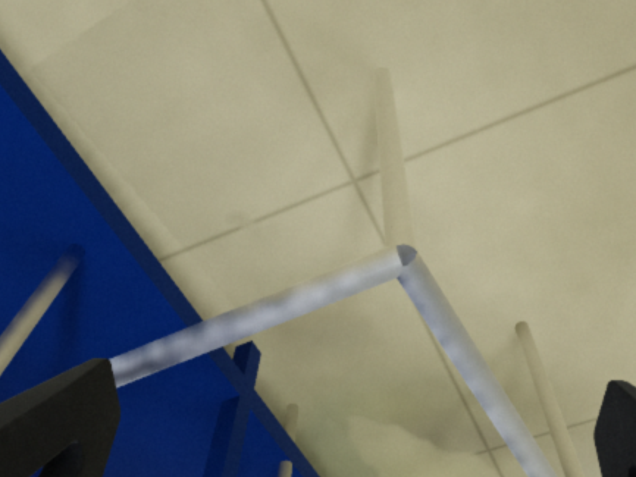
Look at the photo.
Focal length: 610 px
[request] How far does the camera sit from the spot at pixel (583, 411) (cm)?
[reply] 103.7 cm
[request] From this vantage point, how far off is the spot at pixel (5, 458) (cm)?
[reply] 8.3 cm
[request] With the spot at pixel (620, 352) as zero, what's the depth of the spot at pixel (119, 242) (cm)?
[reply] -20.1 cm
